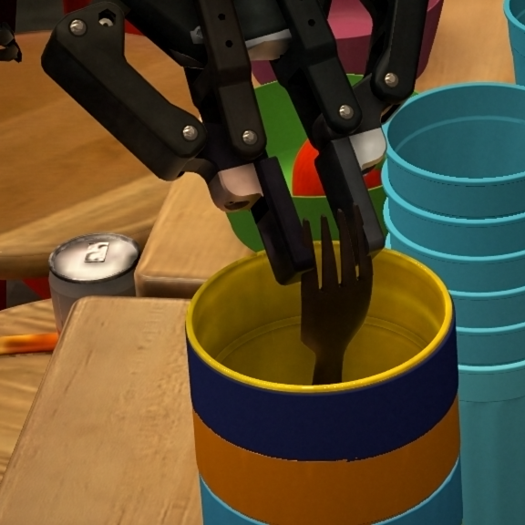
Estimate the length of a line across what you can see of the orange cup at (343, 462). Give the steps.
True size ≈ 8.5 cm
Edges: (198, 470), (458, 456)
Size in pixels = √((458 − 198)² + (470 − 456)²) = 260 px
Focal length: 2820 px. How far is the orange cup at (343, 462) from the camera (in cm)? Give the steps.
Distance = focal length × true size / size in pixels = 2820 × 8.5 / 260 = 92.2 cm
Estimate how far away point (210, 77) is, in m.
0.890
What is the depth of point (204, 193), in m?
1.430
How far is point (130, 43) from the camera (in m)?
2.188
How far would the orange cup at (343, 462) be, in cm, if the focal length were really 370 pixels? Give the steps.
Distance = focal length × true size / size in pixels = 370 × 8.5 / 260 = 12.1 cm
